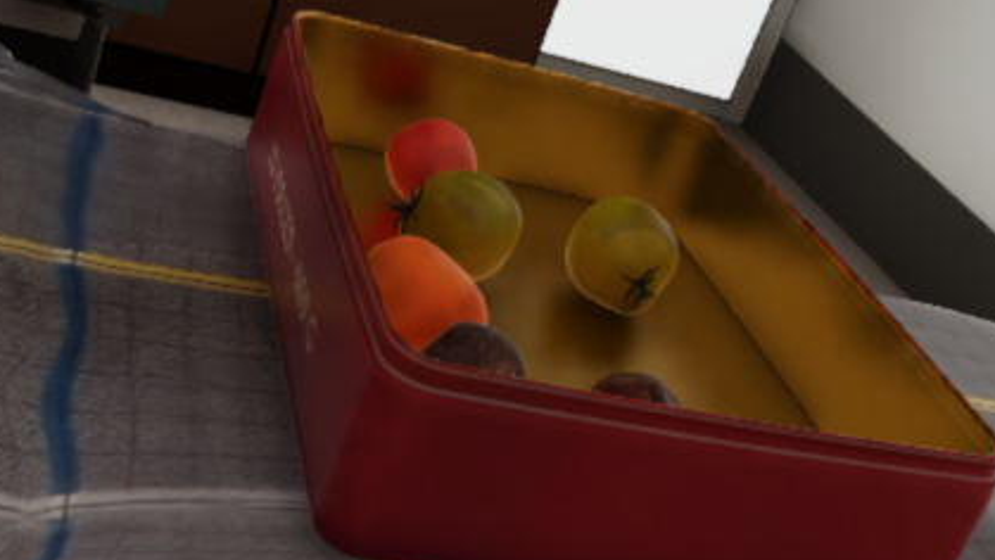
From the image, the width of the green tomato at [611, 236] is estimated at 3.6 cm.
The range from the camera to the green tomato at [611, 236] is 45.6 cm.
